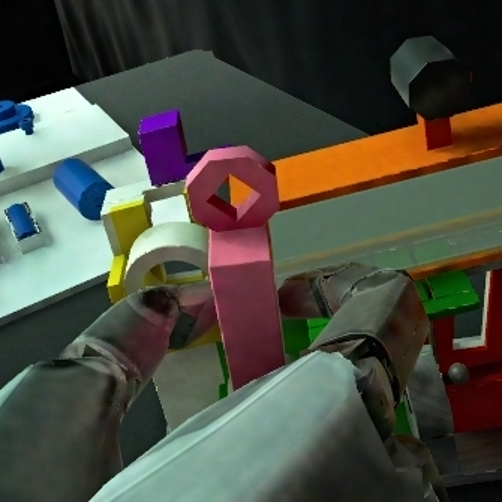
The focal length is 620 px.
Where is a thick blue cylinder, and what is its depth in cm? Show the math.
Location: (78, 173)
Opposite edges: (70, 203), (97, 172)
Size in the image = √((97 - 70)² + (203 - 172)²) = 41 px
Real size ≈ 3.1 cm
Distance = focal length × real size / size in the image = 620 × 3.1 / 41 = 46.9 cm
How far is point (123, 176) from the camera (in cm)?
54.3
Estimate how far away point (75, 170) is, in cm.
49.3
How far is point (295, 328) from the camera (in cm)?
27.5
